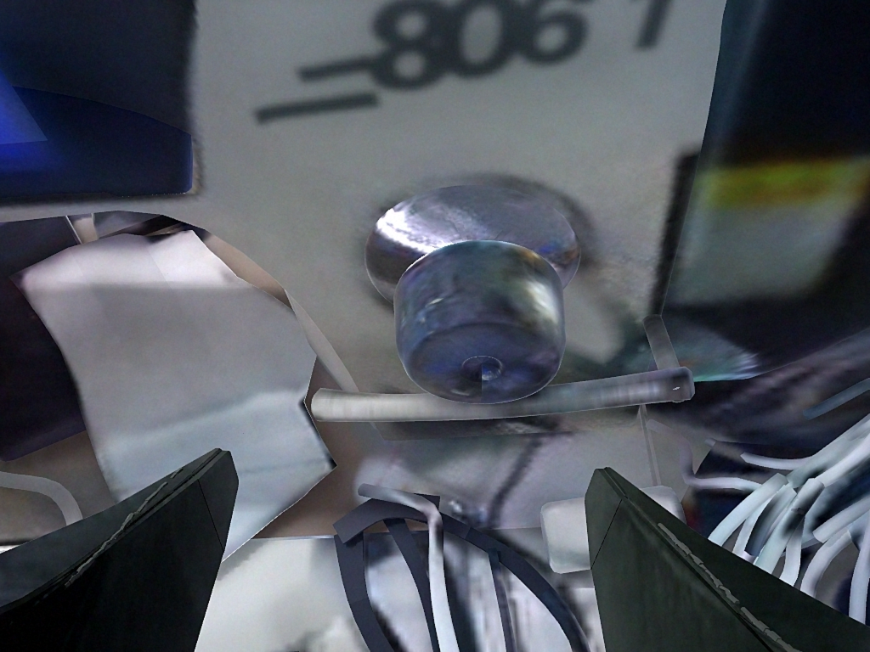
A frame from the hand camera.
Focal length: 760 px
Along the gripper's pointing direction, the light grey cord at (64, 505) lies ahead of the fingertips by 6 cm.
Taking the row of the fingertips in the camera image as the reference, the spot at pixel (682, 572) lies below it.
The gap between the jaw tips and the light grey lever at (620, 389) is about 9 cm.
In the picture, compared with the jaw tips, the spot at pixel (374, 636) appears lower.
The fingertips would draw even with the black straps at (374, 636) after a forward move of 2 cm.
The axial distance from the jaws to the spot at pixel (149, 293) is 16 cm.
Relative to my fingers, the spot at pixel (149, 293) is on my left.
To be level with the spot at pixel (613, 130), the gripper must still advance 7 cm.
